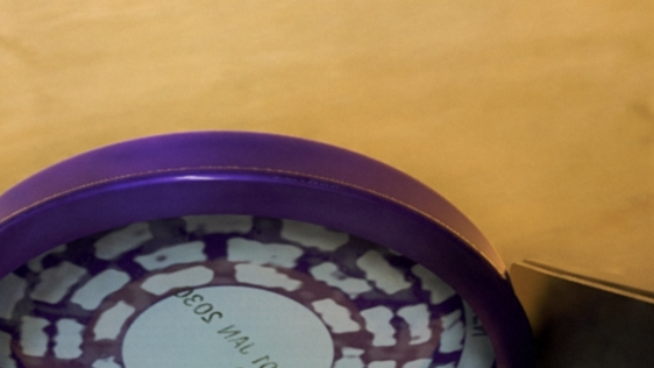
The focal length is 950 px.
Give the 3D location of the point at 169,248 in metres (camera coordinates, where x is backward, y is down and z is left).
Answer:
(-0.094, 0.006, 0.016)

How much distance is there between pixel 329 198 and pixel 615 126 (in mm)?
77

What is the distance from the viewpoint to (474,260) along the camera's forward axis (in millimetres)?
88

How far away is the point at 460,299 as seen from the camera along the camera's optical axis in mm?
104

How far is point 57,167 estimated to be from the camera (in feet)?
0.281

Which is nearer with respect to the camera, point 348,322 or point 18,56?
point 348,322

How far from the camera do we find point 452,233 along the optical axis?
3.40 inches

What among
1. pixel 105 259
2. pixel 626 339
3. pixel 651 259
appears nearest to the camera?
pixel 626 339

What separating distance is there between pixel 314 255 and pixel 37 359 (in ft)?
0.113

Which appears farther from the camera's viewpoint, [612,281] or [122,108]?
[122,108]

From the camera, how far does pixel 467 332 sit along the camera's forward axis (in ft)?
0.353

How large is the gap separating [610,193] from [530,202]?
12mm

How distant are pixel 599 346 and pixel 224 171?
0.035m

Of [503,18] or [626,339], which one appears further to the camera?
[503,18]

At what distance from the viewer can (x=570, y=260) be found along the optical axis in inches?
5.61

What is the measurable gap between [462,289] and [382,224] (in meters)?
0.012

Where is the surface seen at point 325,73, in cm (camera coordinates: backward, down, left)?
(-14.5, -1.7, 0.0)

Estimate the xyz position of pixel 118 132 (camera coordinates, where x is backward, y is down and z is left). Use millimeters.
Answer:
(-144, -8, 32)

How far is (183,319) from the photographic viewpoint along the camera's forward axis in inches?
4.03

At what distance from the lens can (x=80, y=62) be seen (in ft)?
0.476

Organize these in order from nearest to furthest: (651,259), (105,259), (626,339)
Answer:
(626,339), (105,259), (651,259)

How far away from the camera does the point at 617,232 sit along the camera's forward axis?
0.469 ft

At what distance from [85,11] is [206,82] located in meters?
0.022
